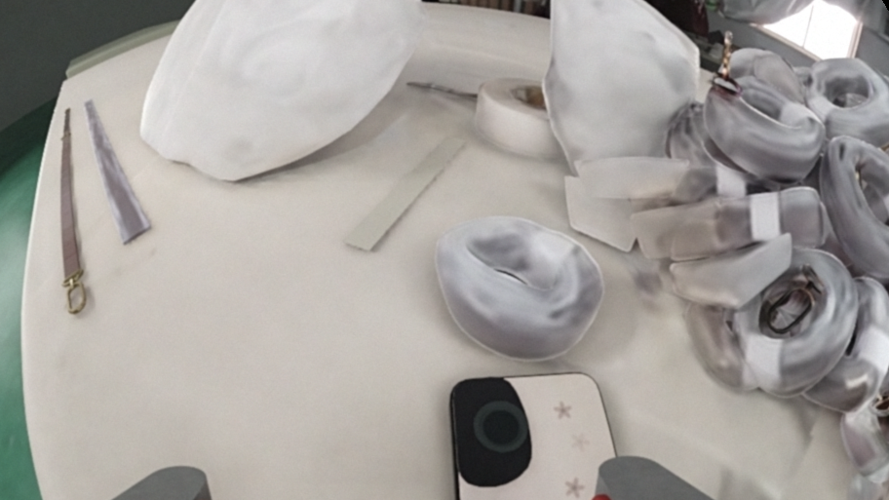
<question>In the real world, how wide is the packed grey strap coil at (557,316), in centimetres?</question>
<answer>About 9.0 centimetres, judging by the image.</answer>
<question>What's the camera's distance to the packed grey strap coil at (557,316), in centimetres?</question>
<answer>Its depth is about 17.2 centimetres.</answer>
